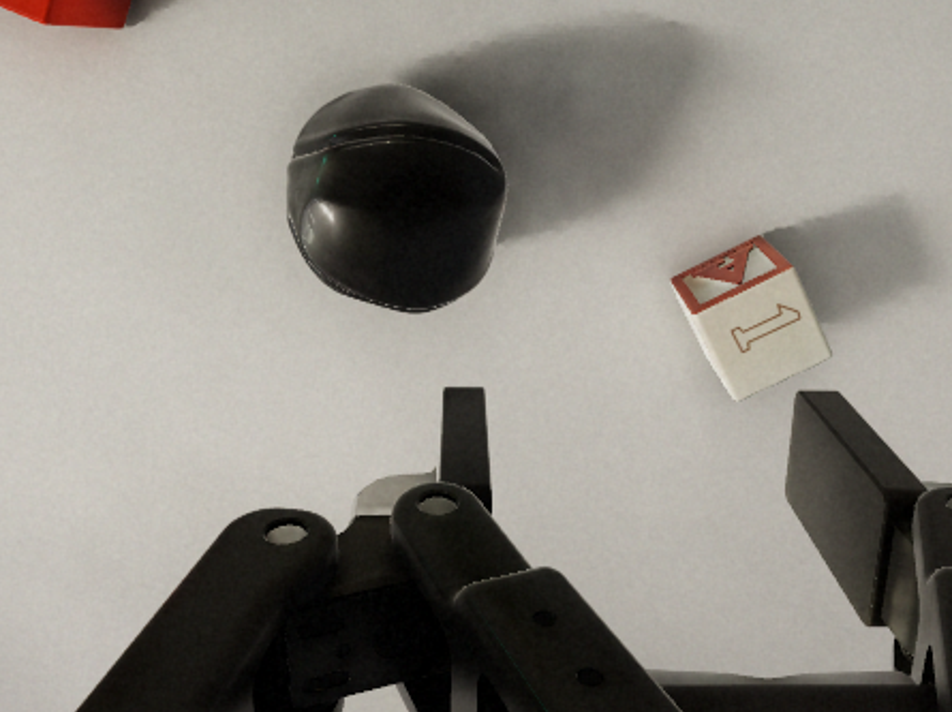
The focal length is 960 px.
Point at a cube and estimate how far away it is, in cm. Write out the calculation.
Location: (781, 326)
Edges: (721, 252), (783, 380)
Apparent span = sqrt((783 - 721)^2 + (380 - 252)^2) = 142 px
Real span: about 4.1 cm
Distance = focal length * real span / apparent span = 960 * 4.1 / 142 = 27.7 cm
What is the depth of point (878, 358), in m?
0.299
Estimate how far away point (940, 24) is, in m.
0.267
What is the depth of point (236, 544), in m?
0.112
